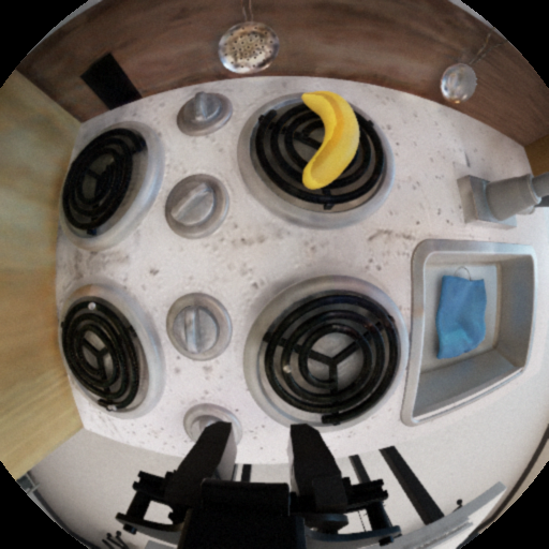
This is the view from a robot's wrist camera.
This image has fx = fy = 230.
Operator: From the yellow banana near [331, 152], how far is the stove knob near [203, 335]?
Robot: 15.1 centimeters.
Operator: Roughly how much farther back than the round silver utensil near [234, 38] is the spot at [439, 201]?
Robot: 6.0 centimeters.
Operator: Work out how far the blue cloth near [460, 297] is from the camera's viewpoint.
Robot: 22.5 centimeters.
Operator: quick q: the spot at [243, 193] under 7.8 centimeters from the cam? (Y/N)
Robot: N.
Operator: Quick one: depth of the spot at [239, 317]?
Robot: 16.8 centimeters.
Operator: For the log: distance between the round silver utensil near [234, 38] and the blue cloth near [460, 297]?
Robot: 36.8 centimeters.
